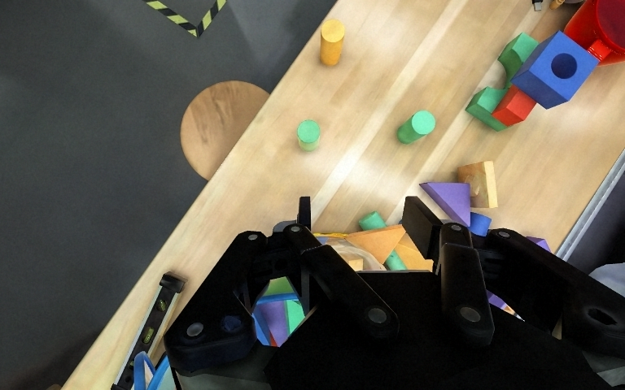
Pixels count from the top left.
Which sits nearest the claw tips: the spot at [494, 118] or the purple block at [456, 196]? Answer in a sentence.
Measured against the spot at [494, 118] and the purple block at [456, 196], the gripper tips sit closer to the purple block at [456, 196].

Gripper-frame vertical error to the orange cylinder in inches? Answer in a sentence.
The vertical component of the orange cylinder's offset from the gripper axis, in the wrist image, is 5.1 in up.

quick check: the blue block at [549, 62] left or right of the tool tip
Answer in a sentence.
The blue block at [549, 62] is positioned to the gripper's right.

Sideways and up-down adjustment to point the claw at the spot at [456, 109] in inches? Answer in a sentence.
In the plane at right angles to the fingers, the tool must move to align with the spot at [456, 109] by 9.7 in to the right and 0.9 in up.

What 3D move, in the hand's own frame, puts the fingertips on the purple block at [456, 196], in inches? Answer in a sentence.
Measured from the fingertips in the end effector's frame, the purple block at [456, 196] lies 8.8 in to the right, 4.3 in down and 9.9 in forward.

